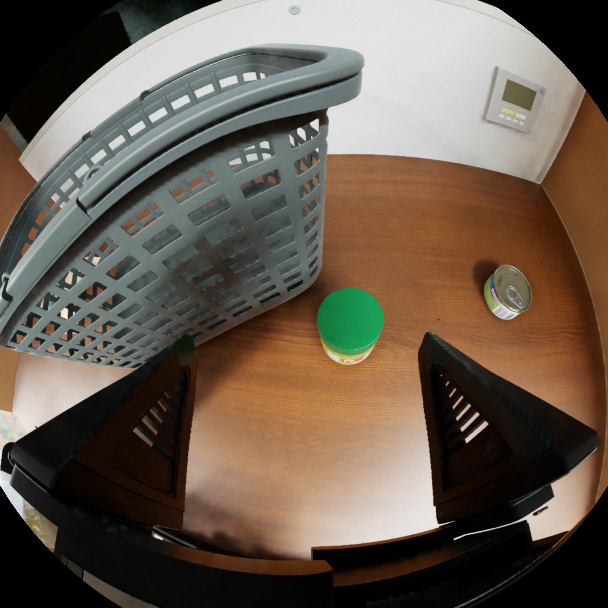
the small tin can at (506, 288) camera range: 260 millimetres
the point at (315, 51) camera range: 100 millimetres
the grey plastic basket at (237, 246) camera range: 362 millimetres
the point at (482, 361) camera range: 262 millimetres
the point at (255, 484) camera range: 246 millimetres
